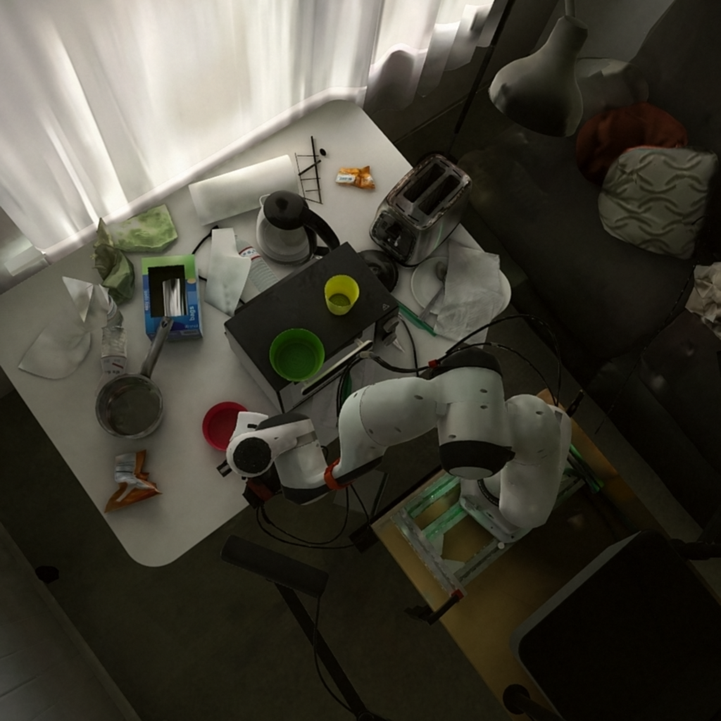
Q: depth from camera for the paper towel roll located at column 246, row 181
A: 1.66 m, roughly.
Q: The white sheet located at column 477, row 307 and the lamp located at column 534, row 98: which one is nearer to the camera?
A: I'd say the lamp.
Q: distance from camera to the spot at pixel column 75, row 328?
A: It's 1.51 m away.
